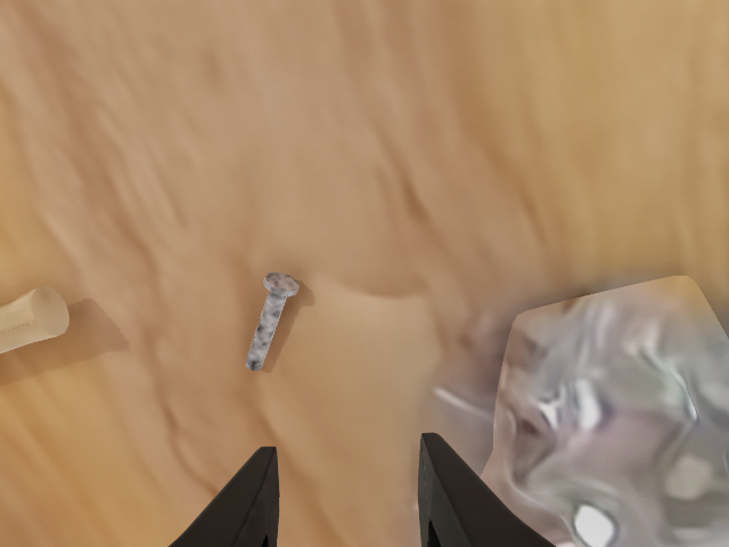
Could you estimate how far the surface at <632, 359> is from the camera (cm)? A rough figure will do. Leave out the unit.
15

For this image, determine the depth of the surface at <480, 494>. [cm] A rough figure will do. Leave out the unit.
8

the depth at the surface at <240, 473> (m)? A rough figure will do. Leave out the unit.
0.10

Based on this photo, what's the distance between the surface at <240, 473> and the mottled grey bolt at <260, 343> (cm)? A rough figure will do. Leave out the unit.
6

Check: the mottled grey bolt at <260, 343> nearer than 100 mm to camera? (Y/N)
N

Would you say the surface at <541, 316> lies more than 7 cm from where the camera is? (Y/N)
Y

